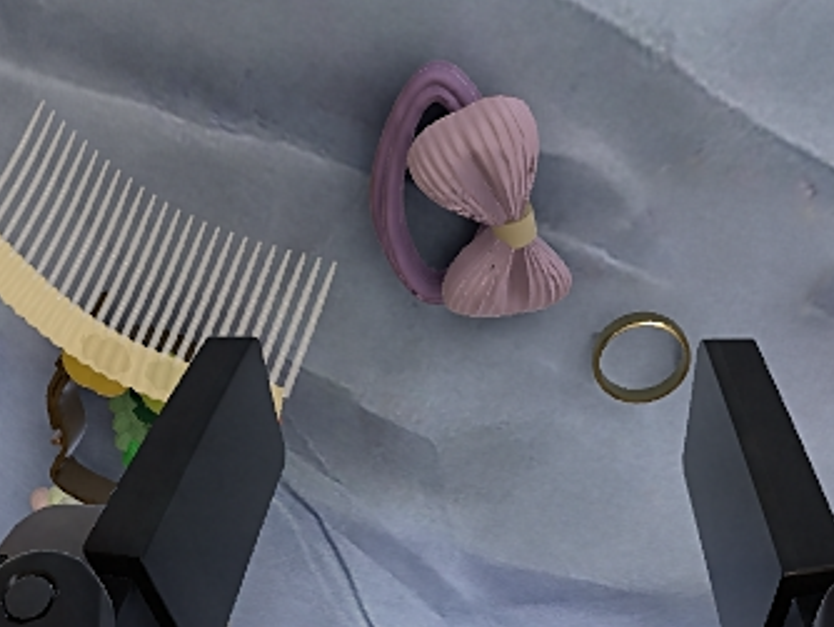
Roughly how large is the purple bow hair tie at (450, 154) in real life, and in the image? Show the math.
Real span ≈ 5.0 cm
Opposite edges: (429, 62), (487, 317)
Apparent span = √((487 − 429)² + (317 − 62)²) = 262 px
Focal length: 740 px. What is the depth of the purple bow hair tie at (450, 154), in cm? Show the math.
Distance = focal length × real span / apparent span = 740 × 5.0 / 262 = 14.1 cm
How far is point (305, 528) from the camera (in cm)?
18.6
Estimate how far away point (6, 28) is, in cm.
13.0
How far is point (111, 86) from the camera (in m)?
0.137
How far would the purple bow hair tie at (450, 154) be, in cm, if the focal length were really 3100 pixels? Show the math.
Distance = focal length × real span / apparent span = 3100 × 5.0 / 262 = 59.2 cm
